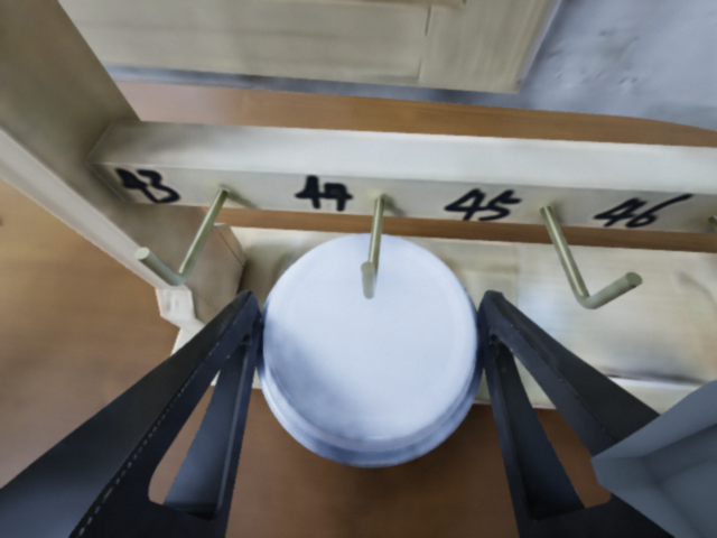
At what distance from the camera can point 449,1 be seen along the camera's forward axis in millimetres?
193

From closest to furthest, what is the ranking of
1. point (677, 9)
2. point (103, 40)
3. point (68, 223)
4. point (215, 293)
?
point (68, 223) < point (215, 293) < point (677, 9) < point (103, 40)

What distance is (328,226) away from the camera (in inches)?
7.70

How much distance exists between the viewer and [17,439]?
0.454 feet

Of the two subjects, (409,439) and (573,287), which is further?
(409,439)

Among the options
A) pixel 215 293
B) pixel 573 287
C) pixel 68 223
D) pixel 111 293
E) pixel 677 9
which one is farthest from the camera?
pixel 677 9

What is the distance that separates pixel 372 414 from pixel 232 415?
1.66 inches

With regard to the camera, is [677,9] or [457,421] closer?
[457,421]

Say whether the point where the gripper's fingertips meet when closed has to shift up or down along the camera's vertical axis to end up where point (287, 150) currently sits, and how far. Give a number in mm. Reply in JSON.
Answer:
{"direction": "up", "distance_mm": 40}

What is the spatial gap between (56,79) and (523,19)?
25.0cm

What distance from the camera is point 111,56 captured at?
253mm

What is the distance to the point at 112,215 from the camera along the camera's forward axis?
7.8 cm

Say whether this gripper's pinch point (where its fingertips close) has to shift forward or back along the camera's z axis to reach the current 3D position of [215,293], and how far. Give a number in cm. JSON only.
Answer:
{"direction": "forward", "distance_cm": 2.7}

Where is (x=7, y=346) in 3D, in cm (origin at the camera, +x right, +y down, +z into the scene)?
(-18.5, 4.1, 15.9)

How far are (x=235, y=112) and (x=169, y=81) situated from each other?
0.09 m

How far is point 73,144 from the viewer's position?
0.218 feet

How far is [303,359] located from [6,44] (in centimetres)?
8.9

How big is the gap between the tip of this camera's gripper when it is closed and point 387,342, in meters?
0.02

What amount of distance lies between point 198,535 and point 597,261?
204 mm

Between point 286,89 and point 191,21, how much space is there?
0.261 ft

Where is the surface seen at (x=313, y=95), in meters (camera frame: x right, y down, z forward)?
(-0.039, -0.150, 0.262)

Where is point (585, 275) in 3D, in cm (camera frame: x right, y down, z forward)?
(12.1, 0.3, 16.1)

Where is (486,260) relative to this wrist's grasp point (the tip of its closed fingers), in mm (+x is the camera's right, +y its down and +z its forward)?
(66, -16, 58)

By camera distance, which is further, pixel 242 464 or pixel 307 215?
pixel 307 215

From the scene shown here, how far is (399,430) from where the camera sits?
3.17 inches

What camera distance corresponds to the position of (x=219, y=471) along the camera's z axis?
84 millimetres

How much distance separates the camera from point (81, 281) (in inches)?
6.95
